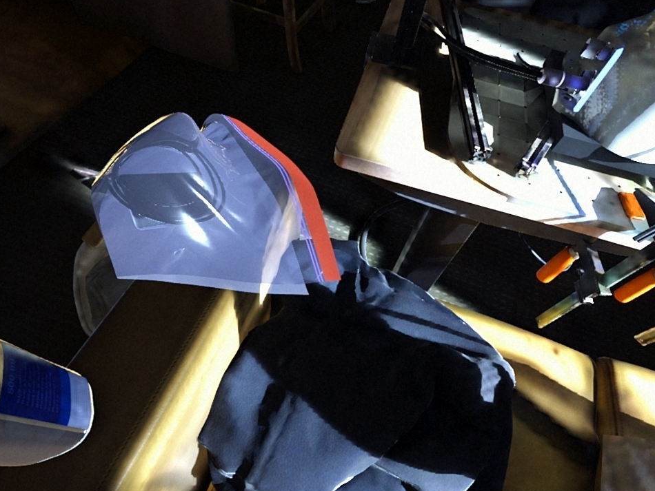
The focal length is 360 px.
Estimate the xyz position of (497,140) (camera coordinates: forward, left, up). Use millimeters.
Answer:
(487, -231, 142)

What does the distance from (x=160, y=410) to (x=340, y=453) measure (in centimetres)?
18.8

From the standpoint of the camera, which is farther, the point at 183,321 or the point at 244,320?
the point at 244,320

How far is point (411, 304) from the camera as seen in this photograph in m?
0.524

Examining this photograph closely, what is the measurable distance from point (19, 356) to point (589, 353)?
55.13 inches

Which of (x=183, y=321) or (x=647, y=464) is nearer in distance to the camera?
(x=183, y=321)

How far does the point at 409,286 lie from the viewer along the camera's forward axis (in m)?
0.563

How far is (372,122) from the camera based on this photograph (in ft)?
1.621

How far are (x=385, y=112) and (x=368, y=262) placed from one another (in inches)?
30.52

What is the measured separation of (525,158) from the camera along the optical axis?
0.431 metres

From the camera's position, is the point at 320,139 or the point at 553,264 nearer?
the point at 553,264

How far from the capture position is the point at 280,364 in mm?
460

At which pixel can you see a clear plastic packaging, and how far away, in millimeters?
(156,224), 330 millimeters

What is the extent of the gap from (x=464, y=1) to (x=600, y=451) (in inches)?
33.68

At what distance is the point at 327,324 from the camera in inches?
20.31

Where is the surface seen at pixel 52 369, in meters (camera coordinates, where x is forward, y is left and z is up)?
(0.272, 0.203, -0.092)

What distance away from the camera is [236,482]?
0.431 meters

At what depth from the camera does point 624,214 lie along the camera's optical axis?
435mm
